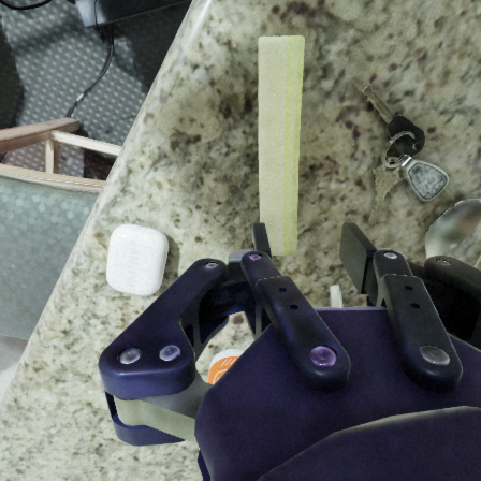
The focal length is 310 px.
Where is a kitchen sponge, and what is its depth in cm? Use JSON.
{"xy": [283, 58], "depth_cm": 14.6}
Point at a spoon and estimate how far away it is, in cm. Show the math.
Position in the image: (451, 220)
Opposite edges: (426, 253), (480, 199)
Apparent span = √((480 − 426)² + (253 − 199)²) = 76 px
Real span ≈ 5.6 cm
Depth = focal length × real span / apparent span = 310 × 5.6 / 76 = 22.8 cm
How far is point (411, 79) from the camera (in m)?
0.211
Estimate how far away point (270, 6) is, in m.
0.194
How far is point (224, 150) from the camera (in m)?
0.228
